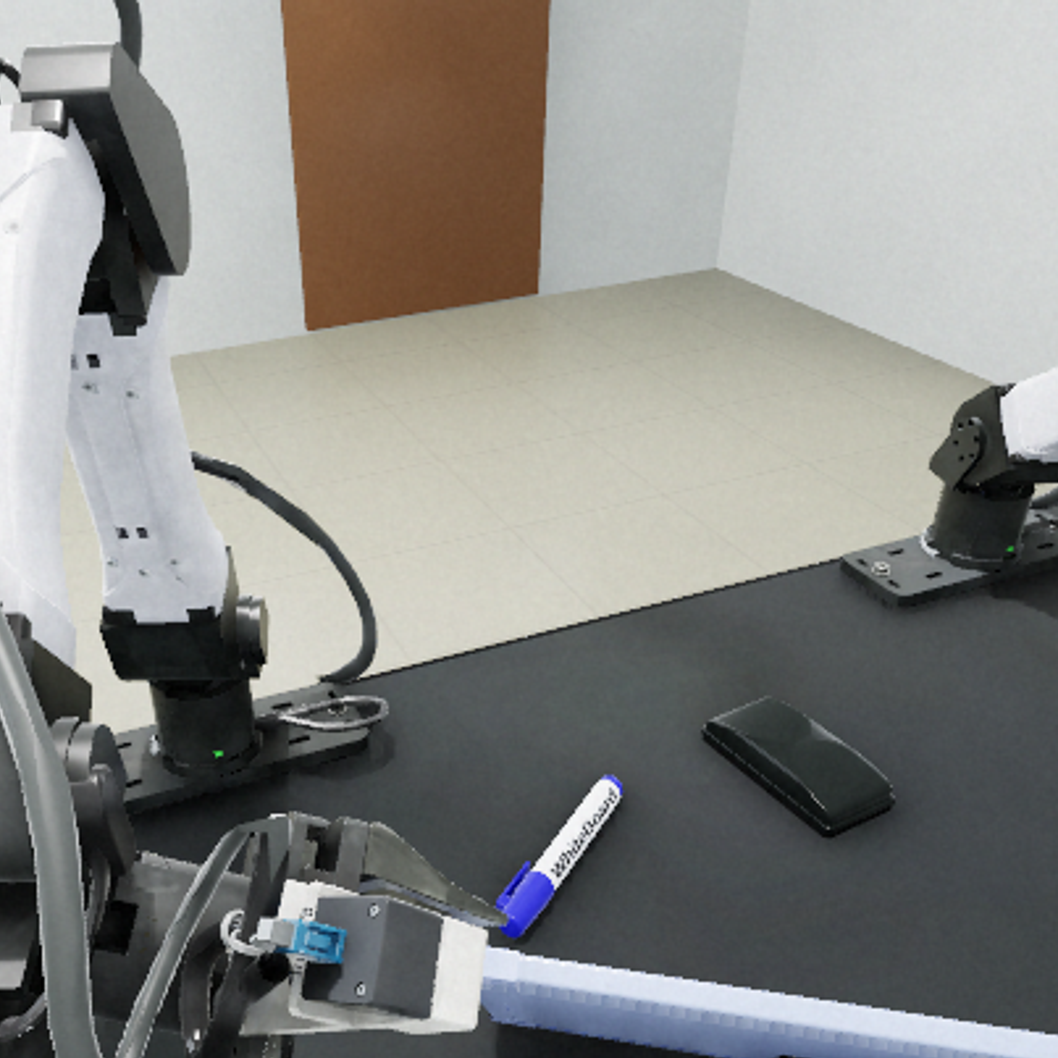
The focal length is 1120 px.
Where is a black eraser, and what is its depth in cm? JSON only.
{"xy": [828, 783], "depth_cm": 66.0}
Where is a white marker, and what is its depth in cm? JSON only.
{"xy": [599, 807], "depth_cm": 66.0}
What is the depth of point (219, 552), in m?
0.62
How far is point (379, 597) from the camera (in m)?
2.32
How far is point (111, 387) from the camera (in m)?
0.49
